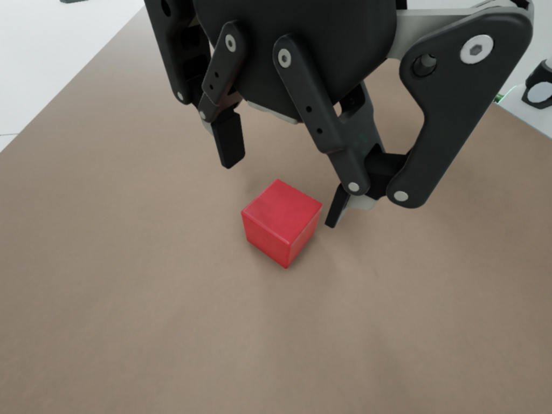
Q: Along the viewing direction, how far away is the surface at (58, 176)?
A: Close to 26.2 centimeters.
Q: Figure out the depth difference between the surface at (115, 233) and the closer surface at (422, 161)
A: Just about 14.4 centimeters.
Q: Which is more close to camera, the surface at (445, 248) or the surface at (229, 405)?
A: The surface at (229, 405), it seems.
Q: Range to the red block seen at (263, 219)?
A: I'd estimate 16.5 centimeters.
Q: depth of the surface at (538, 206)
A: I'd estimate 23.7 centimeters.
